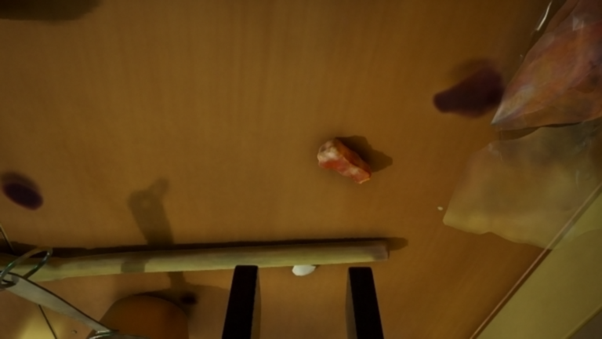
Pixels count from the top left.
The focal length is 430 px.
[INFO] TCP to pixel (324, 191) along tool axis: 8.5 cm.
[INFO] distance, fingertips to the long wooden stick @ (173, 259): 13.1 cm.
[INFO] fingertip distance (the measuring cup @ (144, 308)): 18.0 cm.
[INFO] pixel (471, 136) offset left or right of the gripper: Right 7.6 cm.
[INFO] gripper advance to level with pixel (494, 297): 9.7 cm.
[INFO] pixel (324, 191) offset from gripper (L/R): Right 1.1 cm.
